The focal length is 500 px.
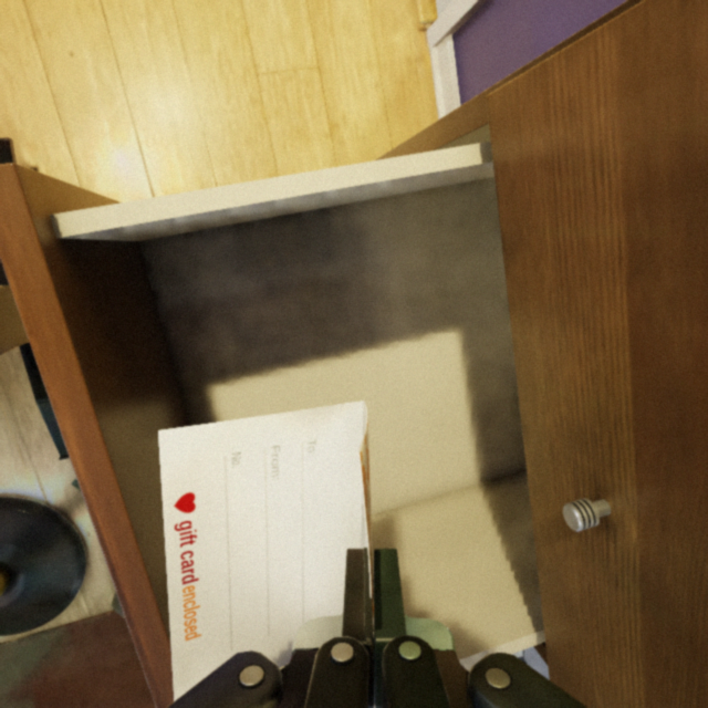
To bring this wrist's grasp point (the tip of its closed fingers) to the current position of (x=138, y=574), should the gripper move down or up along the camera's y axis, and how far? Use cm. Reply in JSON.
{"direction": "down", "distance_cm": 3.8}

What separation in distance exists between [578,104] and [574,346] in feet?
0.294

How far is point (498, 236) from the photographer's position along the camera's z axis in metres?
0.462

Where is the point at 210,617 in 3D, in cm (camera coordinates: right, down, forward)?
(-4.5, 8.3, 15.7)

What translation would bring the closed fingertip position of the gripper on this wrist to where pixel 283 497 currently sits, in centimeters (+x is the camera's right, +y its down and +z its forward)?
(-2.8, -2.1, 0.9)

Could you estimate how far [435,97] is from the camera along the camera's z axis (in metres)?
1.170

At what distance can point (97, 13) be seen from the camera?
0.994m

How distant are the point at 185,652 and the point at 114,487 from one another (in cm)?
9.6

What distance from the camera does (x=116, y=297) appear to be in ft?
0.967

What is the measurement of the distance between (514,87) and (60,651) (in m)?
1.544

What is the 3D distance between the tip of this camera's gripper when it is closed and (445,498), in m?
0.363

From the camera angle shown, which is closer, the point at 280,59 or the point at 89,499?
the point at 89,499

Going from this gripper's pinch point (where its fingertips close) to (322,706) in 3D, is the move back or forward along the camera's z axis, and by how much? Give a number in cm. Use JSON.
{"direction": "back", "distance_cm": 5.8}

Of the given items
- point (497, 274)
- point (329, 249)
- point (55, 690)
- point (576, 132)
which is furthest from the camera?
point (55, 690)

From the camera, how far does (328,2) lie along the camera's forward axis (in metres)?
1.080

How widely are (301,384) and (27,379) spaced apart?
3.076 ft

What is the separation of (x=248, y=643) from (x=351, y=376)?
11.98 inches

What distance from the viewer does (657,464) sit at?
0.566 ft

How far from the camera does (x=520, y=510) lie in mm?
457

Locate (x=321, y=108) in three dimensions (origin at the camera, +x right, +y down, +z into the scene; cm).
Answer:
(-7.3, -55.1, 112.0)

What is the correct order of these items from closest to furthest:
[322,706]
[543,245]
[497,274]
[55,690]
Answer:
[322,706]
[543,245]
[497,274]
[55,690]

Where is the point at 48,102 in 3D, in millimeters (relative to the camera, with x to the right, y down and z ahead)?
(-618, -508, 1006)

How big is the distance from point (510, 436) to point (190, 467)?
1.386 ft

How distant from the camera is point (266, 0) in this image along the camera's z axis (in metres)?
1.053

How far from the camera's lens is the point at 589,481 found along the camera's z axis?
21.5 centimetres

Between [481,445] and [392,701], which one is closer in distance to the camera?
[392,701]
